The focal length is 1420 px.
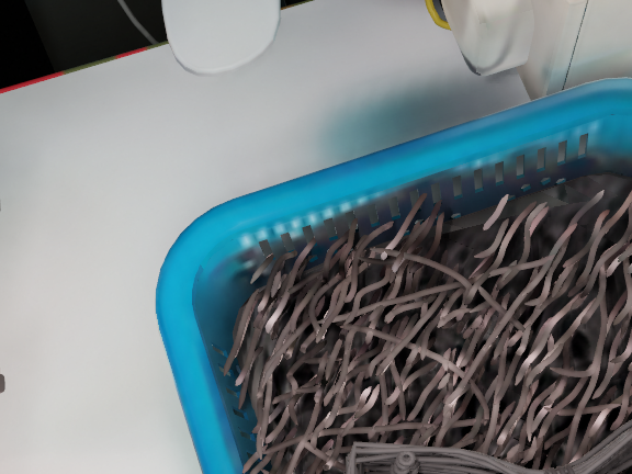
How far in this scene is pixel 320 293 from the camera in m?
0.497

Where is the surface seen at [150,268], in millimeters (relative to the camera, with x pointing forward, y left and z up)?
(573, 67, -13)

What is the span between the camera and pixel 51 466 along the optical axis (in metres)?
0.543

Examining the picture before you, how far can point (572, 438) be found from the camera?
46.4cm

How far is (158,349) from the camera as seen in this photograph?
55.9 centimetres

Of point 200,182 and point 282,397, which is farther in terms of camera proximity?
point 200,182

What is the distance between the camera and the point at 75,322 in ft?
1.856

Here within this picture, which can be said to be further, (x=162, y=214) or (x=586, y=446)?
(x=162, y=214)

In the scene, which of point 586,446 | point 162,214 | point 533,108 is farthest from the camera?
point 162,214

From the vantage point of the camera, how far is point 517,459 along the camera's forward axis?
1.515 feet

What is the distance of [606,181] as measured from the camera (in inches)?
21.03

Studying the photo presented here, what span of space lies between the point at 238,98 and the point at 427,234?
12.2cm

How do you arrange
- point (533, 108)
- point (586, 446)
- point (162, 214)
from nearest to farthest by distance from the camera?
point (586, 446) < point (533, 108) < point (162, 214)

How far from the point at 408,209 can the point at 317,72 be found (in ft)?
0.334

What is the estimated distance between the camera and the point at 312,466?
1.552 feet

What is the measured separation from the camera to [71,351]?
56.1 cm

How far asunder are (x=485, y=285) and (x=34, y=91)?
22.4cm

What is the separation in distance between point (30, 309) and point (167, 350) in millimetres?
99

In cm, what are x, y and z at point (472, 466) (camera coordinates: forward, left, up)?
(45.7, -5.0, -7.3)

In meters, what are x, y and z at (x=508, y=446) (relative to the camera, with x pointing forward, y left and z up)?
(0.478, -0.064, -0.070)

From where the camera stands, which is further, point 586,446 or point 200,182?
point 200,182

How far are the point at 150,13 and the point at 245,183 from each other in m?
0.731

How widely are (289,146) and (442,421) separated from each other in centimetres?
16.8
